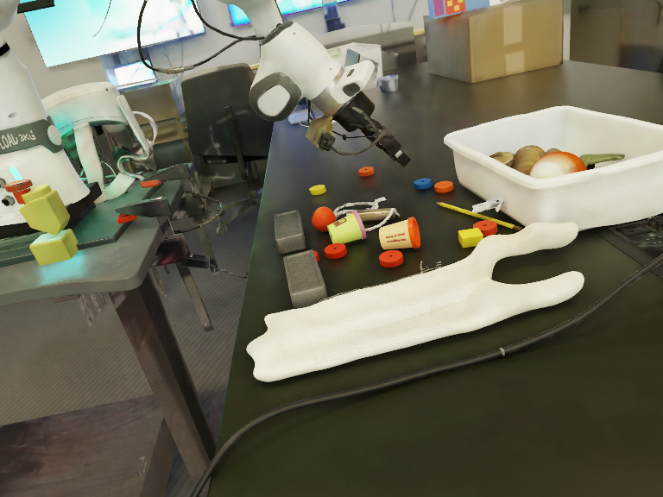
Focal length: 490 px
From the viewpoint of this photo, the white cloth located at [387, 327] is 580mm away.
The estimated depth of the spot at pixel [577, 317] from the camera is 525mm.
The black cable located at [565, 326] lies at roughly 522mm from the camera.
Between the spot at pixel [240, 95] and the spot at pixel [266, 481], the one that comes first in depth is the spot at pixel [266, 481].
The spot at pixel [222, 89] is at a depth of 2453mm.
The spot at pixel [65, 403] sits 1771mm from the camera.
